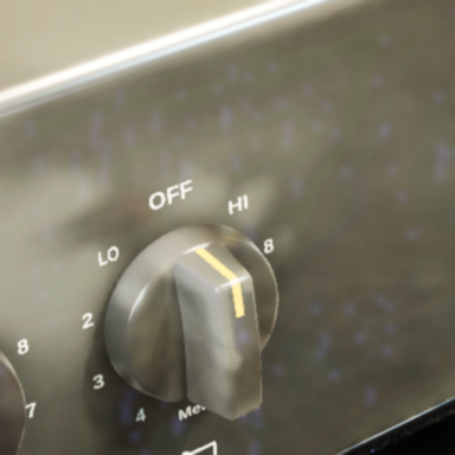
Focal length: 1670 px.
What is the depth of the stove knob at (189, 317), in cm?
43.4
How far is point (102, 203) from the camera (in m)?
0.403
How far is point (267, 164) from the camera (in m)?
0.426
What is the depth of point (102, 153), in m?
0.398
